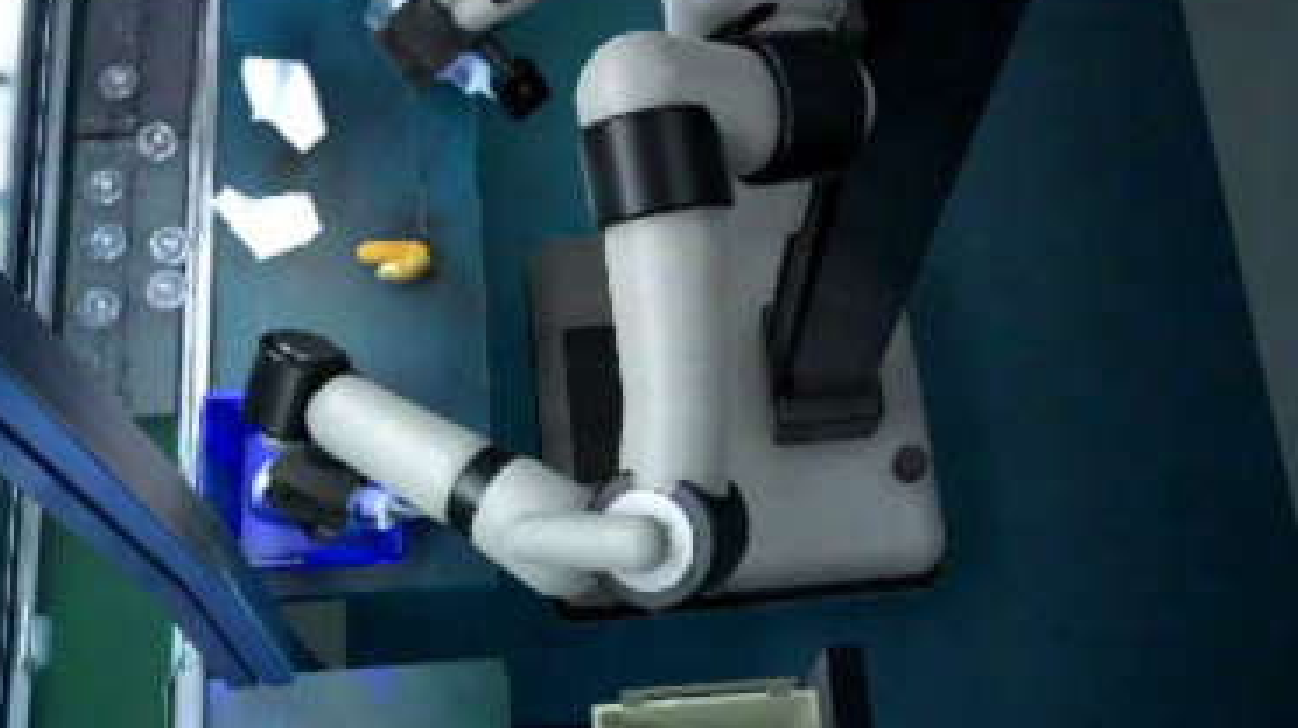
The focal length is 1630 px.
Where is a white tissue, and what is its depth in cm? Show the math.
Pixel: (271, 82)
Opposite edges: (252, 112), (317, 95)
Apparent size = √((317 - 252)² + (112 - 95)²) = 67 px
Physical size ≈ 6.2 cm
Distance = focal length · physical size / apparent size = 1630 · 6.2 / 67 = 150.8 cm
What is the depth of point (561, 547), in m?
0.974
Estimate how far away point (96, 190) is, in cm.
146.1
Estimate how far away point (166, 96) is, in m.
1.508
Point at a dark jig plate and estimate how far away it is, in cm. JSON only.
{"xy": [138, 334], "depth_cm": 142.5}
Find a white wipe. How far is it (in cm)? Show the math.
Pixel: (260, 225)
Opposite edges: (228, 223), (321, 227)
Apparent size = √((321 - 228)² + (227 - 223)²) = 93 px
Physical size ≈ 8.5 cm
Distance = focal length · physical size / apparent size = 1630 · 8.5 / 93 = 149.0 cm
